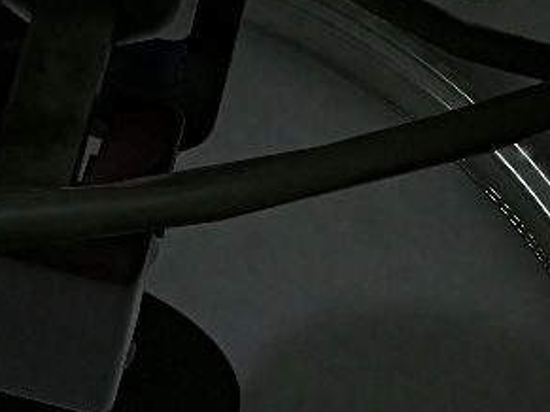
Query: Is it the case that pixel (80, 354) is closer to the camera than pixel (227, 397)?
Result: Yes.
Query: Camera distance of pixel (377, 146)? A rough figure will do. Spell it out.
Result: Thirty-four centimetres.
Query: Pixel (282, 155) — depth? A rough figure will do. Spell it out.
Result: Thirty-four centimetres.
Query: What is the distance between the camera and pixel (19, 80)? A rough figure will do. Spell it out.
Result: Forty centimetres.
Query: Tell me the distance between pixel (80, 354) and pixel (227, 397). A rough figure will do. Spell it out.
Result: Fifteen centimetres.
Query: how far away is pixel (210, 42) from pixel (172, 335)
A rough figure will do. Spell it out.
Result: Fifteen centimetres.
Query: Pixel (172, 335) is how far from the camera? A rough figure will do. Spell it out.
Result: Fifty-seven centimetres.
